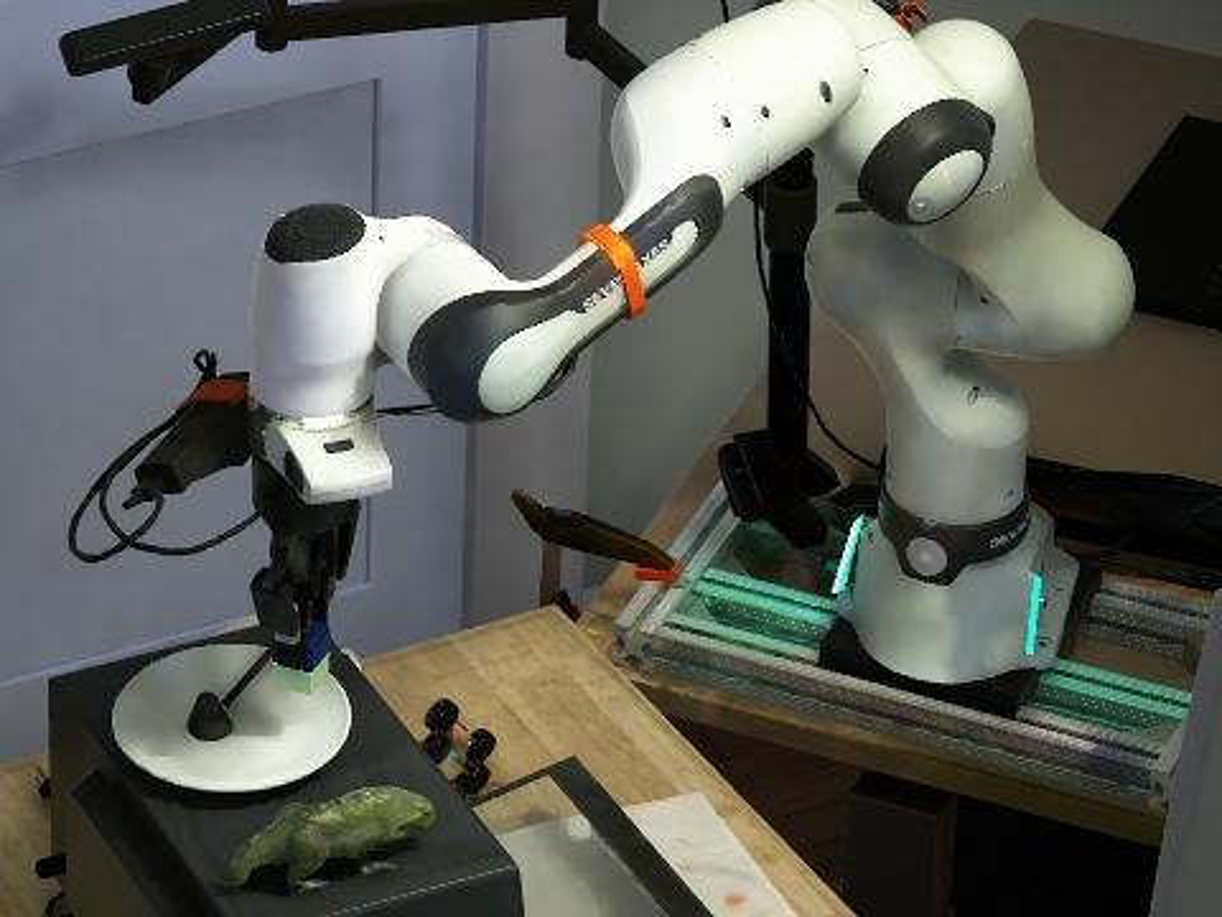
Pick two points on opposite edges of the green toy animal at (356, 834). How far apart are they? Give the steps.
Real size ≈ 15.3 cm
Edge pixels: (232, 862), (435, 817)
Size in pixels = sqrt((435 - 232)^2 + (862 - 817)^2) = 208 px
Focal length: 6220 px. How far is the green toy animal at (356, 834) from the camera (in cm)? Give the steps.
Depth = focal length * real size / size in pixels = 6220 * 15.3 / 208 = 457.5 cm
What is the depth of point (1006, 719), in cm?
494.2
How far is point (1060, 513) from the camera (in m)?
5.160
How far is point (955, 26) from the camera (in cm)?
459.6
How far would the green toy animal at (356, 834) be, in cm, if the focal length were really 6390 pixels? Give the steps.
Depth = focal length * real size / size in pixels = 6390 * 15.3 / 208 = 470.0 cm
